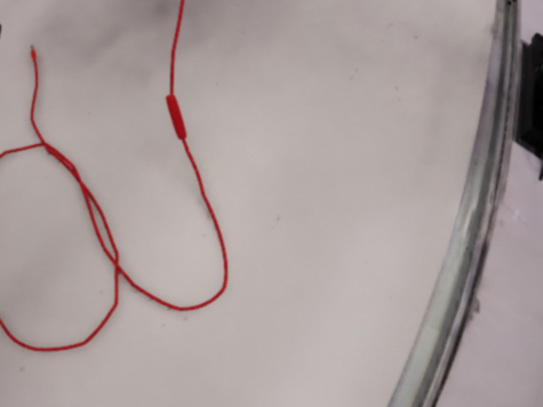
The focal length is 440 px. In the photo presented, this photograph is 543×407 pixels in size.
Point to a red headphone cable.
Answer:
[180, 125]

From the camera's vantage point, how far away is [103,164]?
36.9 cm

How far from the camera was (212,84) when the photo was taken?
0.423 metres

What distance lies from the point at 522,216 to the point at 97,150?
0.438 m

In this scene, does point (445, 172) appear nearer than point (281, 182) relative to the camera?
No

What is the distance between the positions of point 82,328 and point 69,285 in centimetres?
3.8

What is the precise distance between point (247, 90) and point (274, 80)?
0.108 ft

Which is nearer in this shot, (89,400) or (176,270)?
(89,400)

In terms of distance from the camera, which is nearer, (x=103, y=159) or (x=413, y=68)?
(x=103, y=159)

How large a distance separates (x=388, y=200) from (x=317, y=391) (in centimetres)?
18.4

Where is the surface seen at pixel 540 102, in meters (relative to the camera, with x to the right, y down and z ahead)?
(0.333, -0.114, 0.457)

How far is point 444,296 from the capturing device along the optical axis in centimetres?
38.9

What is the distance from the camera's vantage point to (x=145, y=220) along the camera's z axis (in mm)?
356

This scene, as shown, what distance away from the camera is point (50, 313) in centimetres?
31.0

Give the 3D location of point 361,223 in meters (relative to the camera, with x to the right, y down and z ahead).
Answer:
(0.081, 0.019, 0.388)

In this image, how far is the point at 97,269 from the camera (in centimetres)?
33.2

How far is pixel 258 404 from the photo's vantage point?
0.312 meters

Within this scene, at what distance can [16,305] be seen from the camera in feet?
1.004
